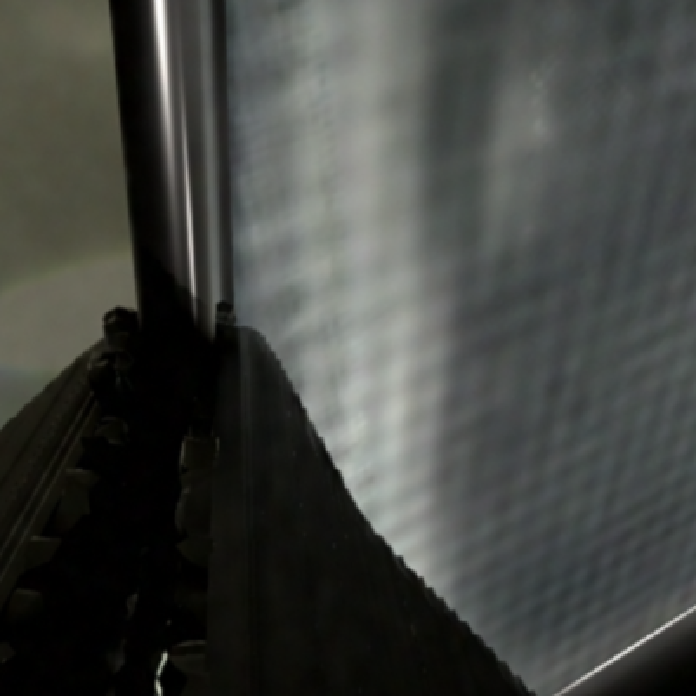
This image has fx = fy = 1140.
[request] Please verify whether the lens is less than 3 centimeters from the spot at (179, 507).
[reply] No.
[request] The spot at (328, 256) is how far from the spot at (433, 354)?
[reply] 2.1 centimeters.
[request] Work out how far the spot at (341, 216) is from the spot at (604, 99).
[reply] 3.1 centimeters.
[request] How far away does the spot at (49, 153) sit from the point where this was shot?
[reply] 25.3 centimeters.
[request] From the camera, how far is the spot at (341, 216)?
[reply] 9.7 centimeters.
